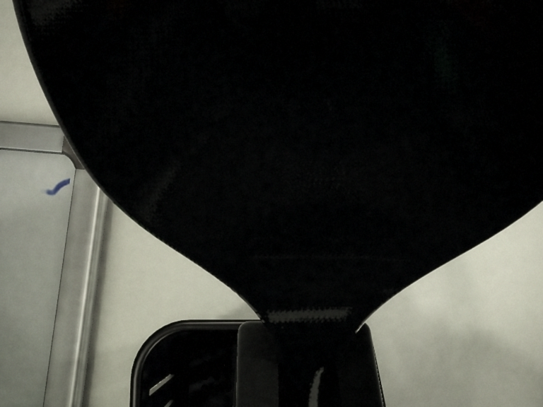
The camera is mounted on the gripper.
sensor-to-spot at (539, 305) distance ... 300mm
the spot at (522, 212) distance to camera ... 76mm
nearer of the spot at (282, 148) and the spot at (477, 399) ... the spot at (282, 148)
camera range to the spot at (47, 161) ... 295mm
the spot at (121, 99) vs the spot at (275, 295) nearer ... the spot at (121, 99)
